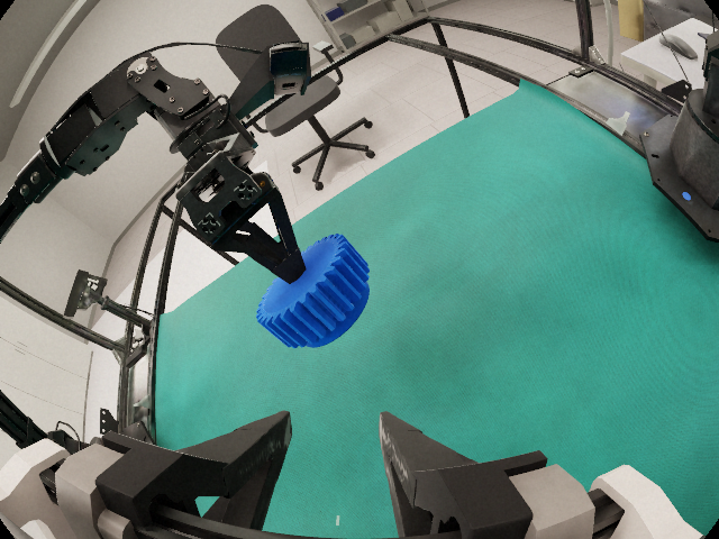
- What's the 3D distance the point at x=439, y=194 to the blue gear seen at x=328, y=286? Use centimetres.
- 24.3 cm
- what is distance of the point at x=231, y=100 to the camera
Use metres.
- 0.192 m
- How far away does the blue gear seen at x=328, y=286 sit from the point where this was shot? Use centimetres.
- 19.9 cm
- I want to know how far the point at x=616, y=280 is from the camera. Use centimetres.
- 22.1 cm
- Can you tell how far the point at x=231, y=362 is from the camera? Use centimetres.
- 39.9 cm
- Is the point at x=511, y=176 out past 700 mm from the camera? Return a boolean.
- false
